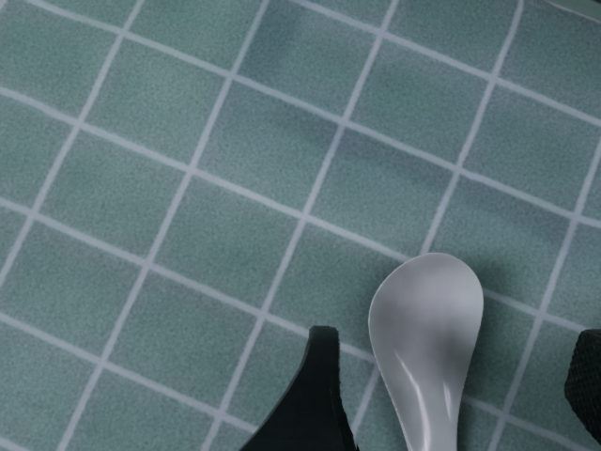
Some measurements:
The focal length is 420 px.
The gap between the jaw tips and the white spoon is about 0.038 m.
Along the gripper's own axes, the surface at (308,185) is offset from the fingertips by 0.038 m left, 0.034 m up and 0.059 m forward.
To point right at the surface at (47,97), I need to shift 0.140 m left and 0.066 m up.
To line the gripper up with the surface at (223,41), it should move 0.071 m left and 0.086 m up.
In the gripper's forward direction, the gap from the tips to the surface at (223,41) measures 0.082 m.
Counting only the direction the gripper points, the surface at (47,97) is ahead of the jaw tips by 0.074 m.
